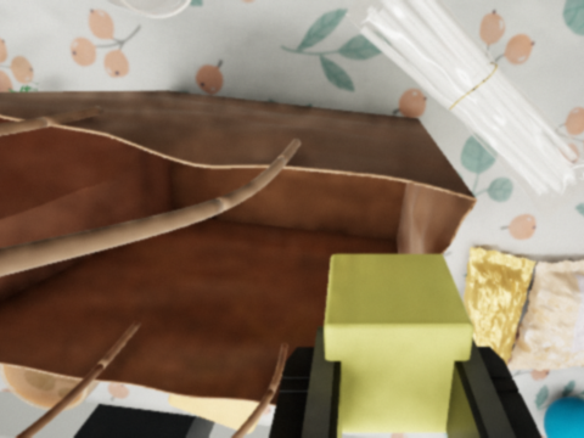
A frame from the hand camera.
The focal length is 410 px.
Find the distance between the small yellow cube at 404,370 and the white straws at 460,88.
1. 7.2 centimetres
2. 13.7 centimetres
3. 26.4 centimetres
3
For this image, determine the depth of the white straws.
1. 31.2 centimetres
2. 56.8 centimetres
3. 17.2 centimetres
1
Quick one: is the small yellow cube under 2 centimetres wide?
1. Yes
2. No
2
